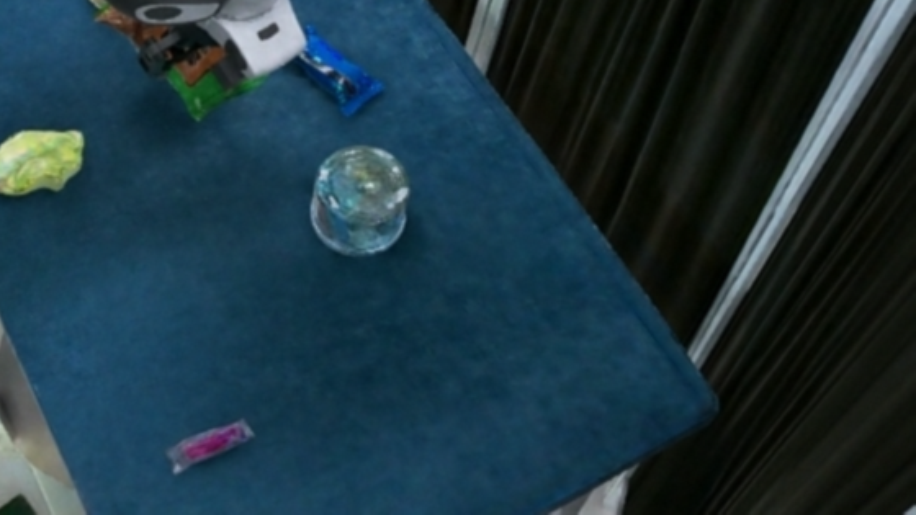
What's the minimum gripper opening that fits around the clear plastic jar @ (354, 200)?
0.09 metres.
